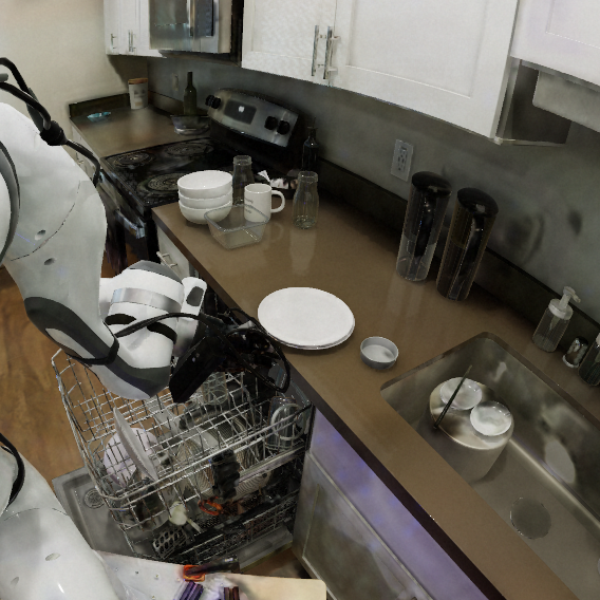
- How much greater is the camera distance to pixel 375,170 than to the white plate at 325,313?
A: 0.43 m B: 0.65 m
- A
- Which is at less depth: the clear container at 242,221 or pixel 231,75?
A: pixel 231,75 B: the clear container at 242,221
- B
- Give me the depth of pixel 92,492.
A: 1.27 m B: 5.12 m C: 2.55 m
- A
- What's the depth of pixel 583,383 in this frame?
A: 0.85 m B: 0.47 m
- A
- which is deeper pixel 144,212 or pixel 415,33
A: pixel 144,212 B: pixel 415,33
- A
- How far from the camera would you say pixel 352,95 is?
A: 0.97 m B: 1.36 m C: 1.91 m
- B
